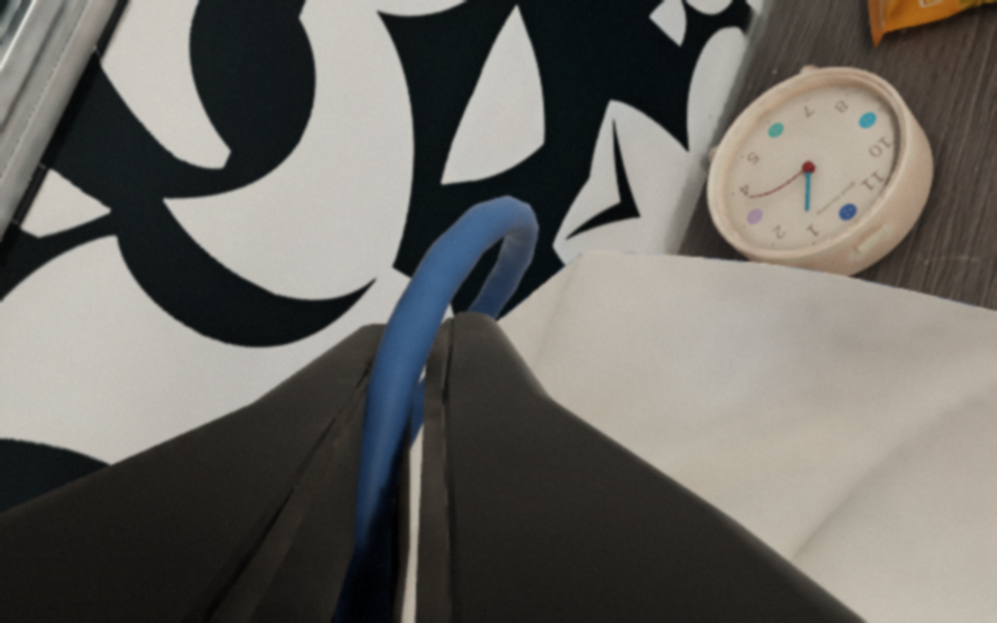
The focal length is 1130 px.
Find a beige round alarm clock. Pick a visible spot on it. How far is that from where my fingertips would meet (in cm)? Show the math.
Where the fingertips would meet: pixel (424, 375), depth: about 11.7 cm
Beige round alarm clock: pixel (796, 151), depth: about 66.1 cm
Ahead = object depth - fingertip depth = 66.1 - 11.7 = 54.4 cm
Right of the fingertips: about 18.3 cm
Down from the fingertips: about -10.0 cm
Straight-line distance = sqrt(ahead^2 + right^2 + down^2) = sqrt(54.4^2 + 18.3^2 + (-10.0)^2) = 58.3 cm
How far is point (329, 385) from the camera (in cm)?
8.6
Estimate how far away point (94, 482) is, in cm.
6.3
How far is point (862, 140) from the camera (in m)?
0.635
